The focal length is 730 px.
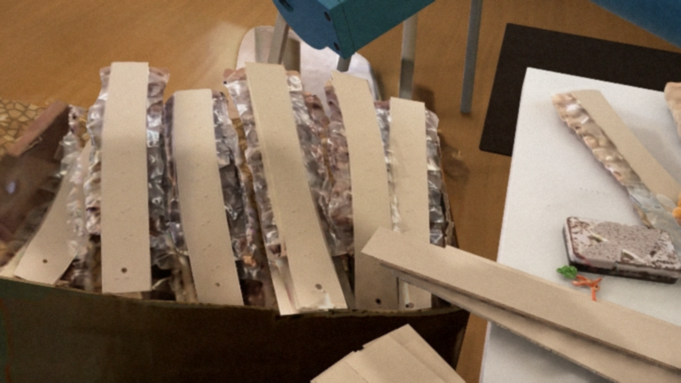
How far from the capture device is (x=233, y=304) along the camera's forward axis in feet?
2.077

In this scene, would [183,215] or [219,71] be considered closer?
[183,215]

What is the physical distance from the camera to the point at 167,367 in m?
0.663

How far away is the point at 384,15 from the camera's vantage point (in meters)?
0.362

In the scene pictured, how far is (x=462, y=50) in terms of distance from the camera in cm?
211.9

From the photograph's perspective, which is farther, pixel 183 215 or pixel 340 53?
pixel 183 215

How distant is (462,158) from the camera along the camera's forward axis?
1.643 meters

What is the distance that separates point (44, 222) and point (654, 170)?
617 millimetres

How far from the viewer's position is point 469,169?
1606 mm

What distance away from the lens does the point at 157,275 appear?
66.8 centimetres

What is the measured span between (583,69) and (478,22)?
19.70 inches

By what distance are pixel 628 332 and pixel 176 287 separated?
38.4 centimetres

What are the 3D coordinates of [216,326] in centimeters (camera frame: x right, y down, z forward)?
(-10.6, 11.5, 62.7)

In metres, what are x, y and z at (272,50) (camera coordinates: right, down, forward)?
(-0.148, -0.306, 1.600)

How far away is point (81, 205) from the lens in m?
0.712

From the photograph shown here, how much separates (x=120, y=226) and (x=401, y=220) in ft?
0.879

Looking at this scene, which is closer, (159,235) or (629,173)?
(159,235)
